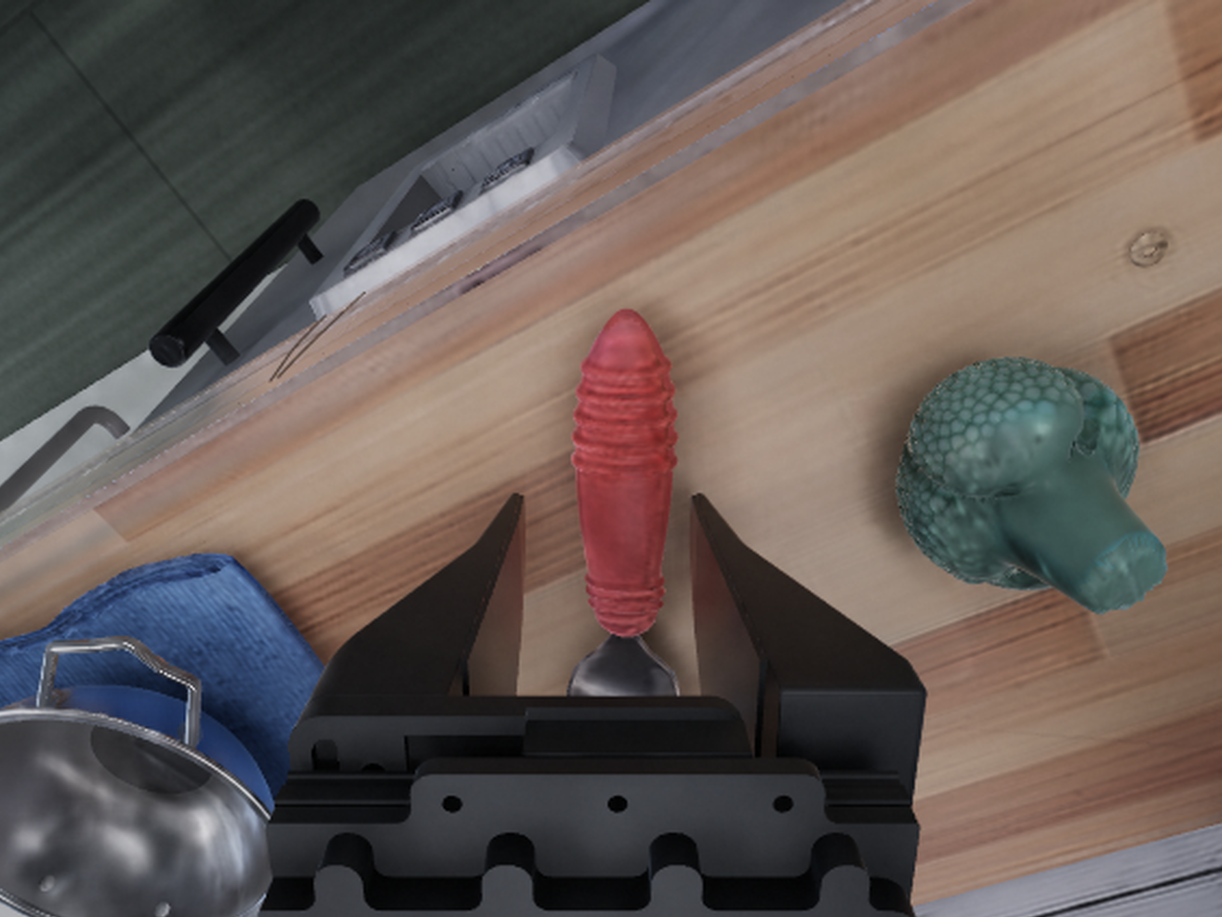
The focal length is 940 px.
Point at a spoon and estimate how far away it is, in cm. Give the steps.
Position in the image: (632, 546)
Edge pixels: (577, 502), (670, 502)
Size in the image = 670 - 577 = 93 px
Physical size ≈ 2.0 cm
Depth = focal length * physical size / size in the image = 940 * 2.0 / 93 = 20.2 cm
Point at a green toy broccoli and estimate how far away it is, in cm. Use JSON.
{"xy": [1019, 437], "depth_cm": 16.8}
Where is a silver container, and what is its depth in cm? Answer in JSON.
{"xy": [63, 833], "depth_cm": 27.4}
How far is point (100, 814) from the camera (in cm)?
27.9
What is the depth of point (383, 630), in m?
0.14
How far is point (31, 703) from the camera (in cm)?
22.8
